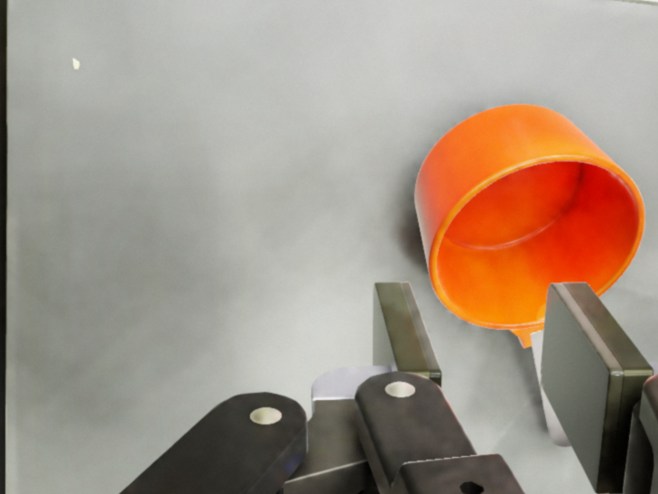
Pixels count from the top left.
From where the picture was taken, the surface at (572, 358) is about 0.154 metres away.
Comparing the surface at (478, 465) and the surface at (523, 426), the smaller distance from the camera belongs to the surface at (478, 465).
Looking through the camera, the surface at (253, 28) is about 0.249 metres away.
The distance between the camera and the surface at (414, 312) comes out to 0.152 metres.
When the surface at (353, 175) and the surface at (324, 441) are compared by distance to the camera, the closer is the surface at (324, 441).
